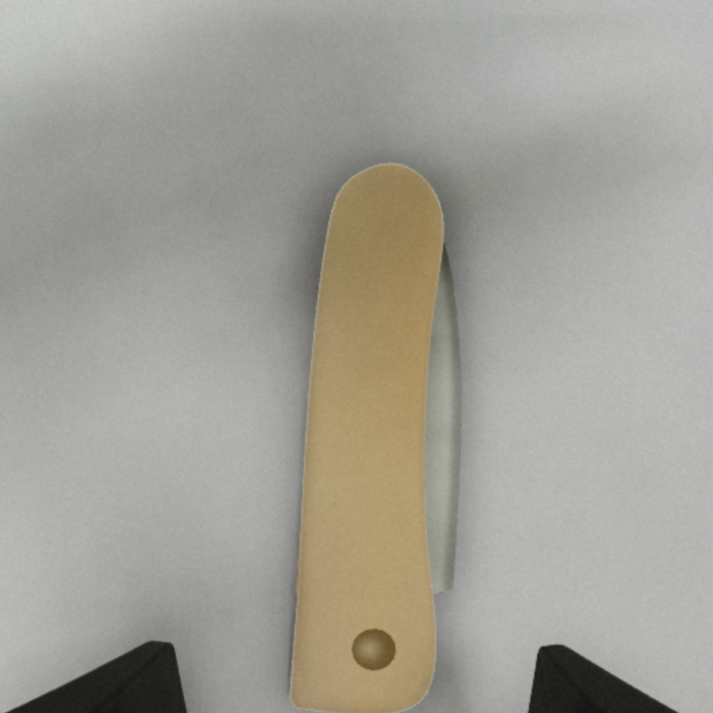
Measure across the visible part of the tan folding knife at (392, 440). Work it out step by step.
Real span ≈ 2.6 cm
Edge pixels: (305, 434), (460, 445)
Span in pixels = sqrt((460 - 305)^2 + (445 - 434)^2) = 155 px
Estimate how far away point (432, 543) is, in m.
0.104
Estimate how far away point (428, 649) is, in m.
0.093
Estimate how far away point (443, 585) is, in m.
0.101
